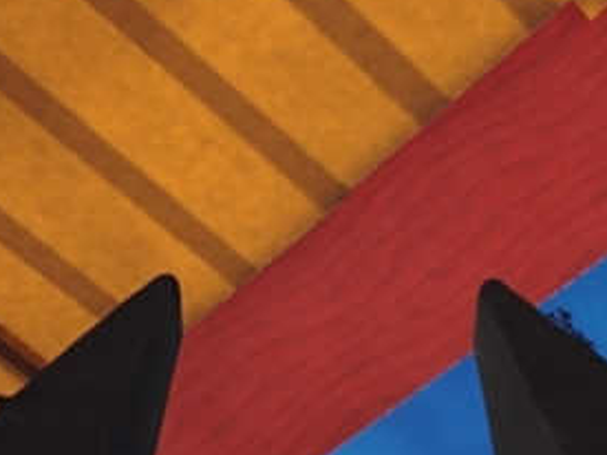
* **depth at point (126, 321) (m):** 0.105
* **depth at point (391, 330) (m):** 0.218
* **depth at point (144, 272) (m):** 0.207
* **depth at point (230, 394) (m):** 0.228
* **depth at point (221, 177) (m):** 0.195
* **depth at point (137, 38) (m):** 0.181
